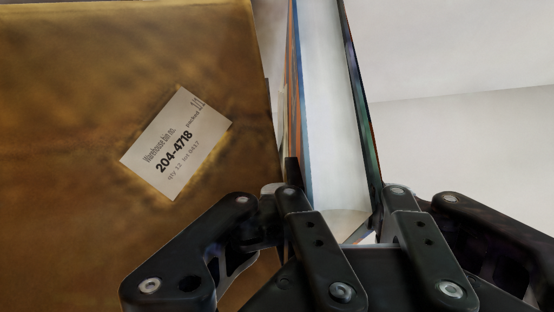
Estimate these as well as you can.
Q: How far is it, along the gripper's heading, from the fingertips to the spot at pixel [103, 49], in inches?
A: 1.8
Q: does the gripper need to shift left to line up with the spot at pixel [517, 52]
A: no
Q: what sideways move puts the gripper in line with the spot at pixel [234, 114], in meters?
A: 0.051 left
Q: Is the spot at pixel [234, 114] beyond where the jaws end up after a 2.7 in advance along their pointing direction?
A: no
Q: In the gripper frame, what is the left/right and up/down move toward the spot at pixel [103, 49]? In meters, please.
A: 0.130 left / 0.062 up
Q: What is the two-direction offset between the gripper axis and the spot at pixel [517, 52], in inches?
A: 10.7 right / 1.8 up
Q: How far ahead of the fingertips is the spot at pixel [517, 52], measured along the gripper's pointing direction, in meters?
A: 0.242
